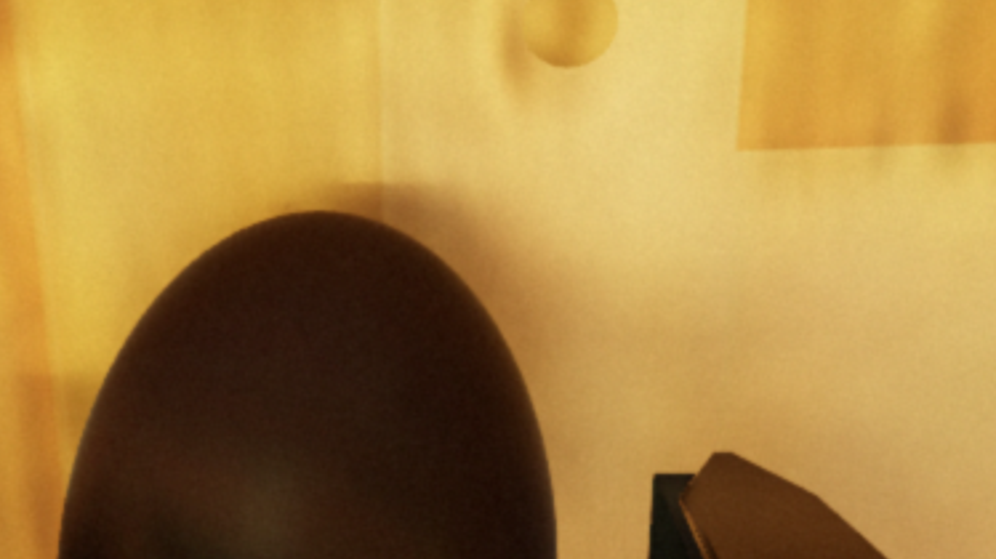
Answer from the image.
Prompt: Do I correct left or right to get aligned with the surface at (648, 469)?
Response: right

Prompt: How far is the surface at (328, 25) from my fingertips in mm? Number only.
Response: 43

Prompt: How far ahead of the fingertips, in the direction they point, is the surface at (648, 469) in mm? Number only.
Response: 17

